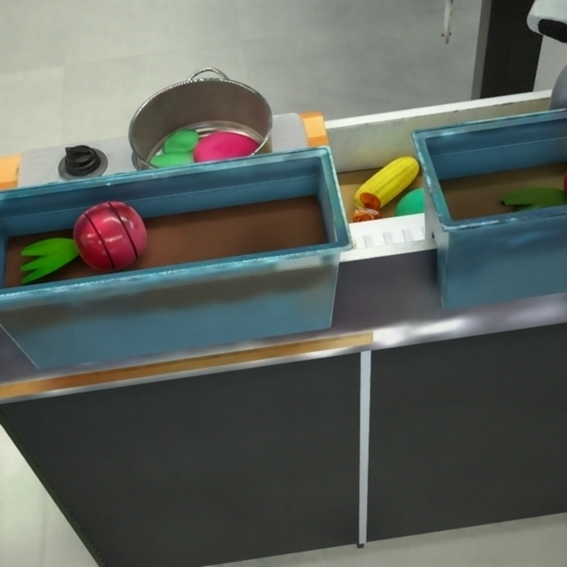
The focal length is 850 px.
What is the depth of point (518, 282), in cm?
65.5
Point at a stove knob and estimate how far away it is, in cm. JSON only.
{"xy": [78, 159], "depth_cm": 84.5}
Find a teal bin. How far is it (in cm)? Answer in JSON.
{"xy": [249, 296], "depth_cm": 61.6}
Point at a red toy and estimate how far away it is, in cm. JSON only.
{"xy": [107, 243], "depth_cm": 59.1}
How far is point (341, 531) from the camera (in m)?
1.10
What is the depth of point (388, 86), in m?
1.80
